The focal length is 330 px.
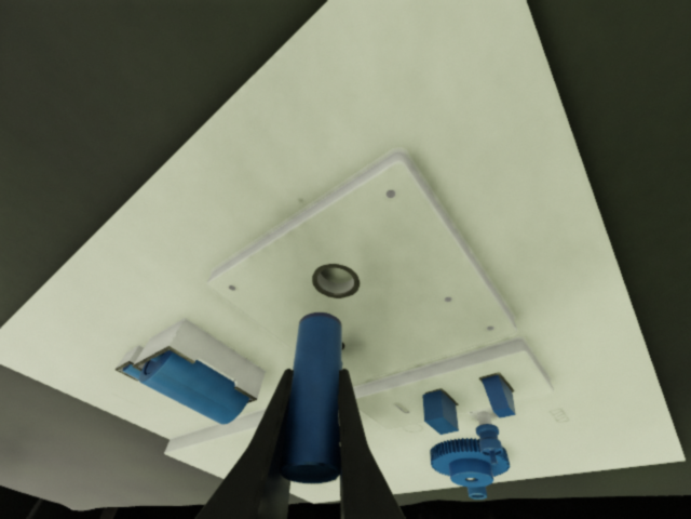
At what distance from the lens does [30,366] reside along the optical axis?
252 millimetres

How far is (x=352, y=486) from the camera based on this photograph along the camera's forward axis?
0.074m

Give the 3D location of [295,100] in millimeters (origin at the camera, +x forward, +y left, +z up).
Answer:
(111, 17, 53)

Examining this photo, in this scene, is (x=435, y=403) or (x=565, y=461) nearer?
(x=435, y=403)

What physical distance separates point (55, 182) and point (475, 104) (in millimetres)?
178

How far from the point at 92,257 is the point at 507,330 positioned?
0.211 m

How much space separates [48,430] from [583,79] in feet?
1.748

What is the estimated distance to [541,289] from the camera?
0.511 feet

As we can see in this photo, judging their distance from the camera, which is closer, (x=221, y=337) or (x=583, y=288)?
(x=583, y=288)

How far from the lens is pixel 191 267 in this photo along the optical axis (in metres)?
0.167

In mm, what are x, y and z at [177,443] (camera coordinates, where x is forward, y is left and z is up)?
(310, 156, -171)

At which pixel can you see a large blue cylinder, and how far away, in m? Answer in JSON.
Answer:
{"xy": [188, 383], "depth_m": 0.188}

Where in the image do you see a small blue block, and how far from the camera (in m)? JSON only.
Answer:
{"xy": [496, 394], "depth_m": 0.185}

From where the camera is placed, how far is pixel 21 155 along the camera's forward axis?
0.142 metres

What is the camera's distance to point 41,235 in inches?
6.77

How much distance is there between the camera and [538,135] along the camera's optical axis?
112 millimetres

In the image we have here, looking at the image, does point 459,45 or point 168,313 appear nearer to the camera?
point 459,45

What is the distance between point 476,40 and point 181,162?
11.0 cm

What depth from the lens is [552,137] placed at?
11.2cm
